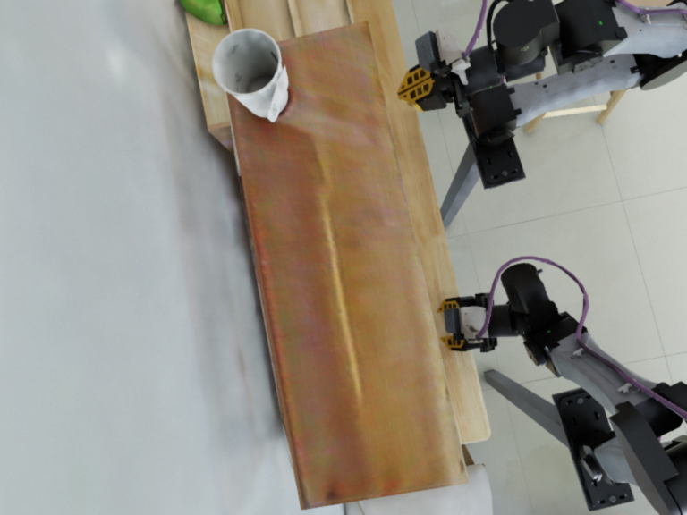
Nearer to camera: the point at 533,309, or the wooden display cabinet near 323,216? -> The wooden display cabinet near 323,216
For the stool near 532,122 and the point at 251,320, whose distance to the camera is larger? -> The stool near 532,122
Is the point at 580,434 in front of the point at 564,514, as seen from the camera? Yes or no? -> Yes
